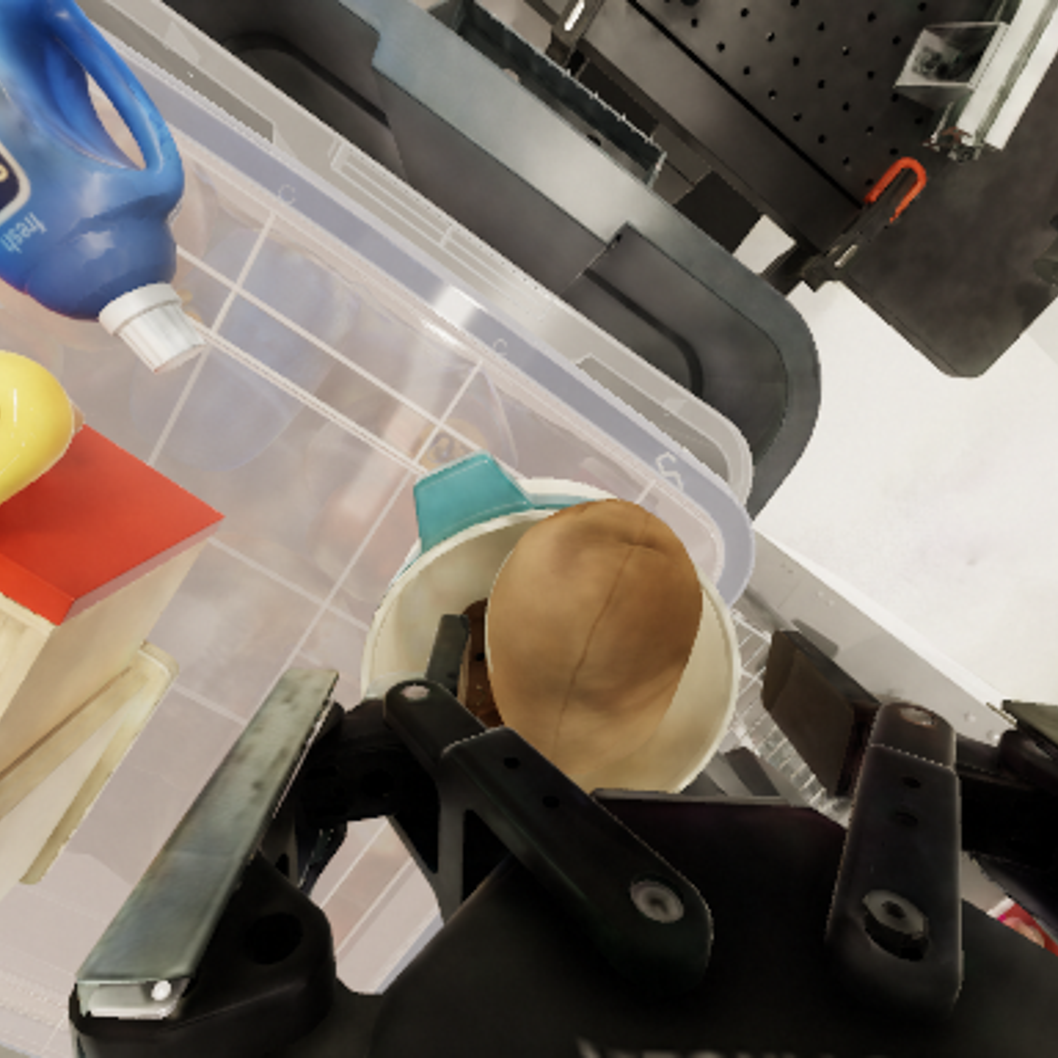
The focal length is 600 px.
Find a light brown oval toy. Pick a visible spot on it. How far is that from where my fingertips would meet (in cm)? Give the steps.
Where the fingertips would meet: pixel (611, 640), depth ~ 16.6 cm
Light brown oval toy: pixel (599, 604), depth ~ 13.1 cm
Ahead = object depth - fingertip depth = 13.1 - 16.6 = -3.5 cm
Right of the fingertips ~ -0.9 cm
Down from the fingertips ~ -1.4 cm
Distance = sqrt(ahead**2 + right**2 + down**2) = sqrt((-3.5)**2 + (-0.9)**2 + (-1.4)**2) = 3.9 cm
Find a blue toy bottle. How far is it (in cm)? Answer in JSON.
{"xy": [17, 97], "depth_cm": 16.6}
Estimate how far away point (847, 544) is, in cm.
132.2
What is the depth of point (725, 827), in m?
0.084
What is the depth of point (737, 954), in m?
0.066
